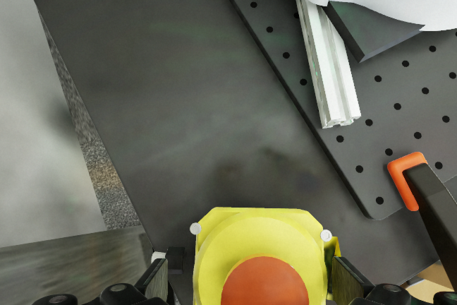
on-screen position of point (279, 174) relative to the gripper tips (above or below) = above
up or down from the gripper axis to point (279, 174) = up
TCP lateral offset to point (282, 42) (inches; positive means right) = +1
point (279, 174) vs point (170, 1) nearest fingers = point (279, 174)
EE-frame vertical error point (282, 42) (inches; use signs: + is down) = -6
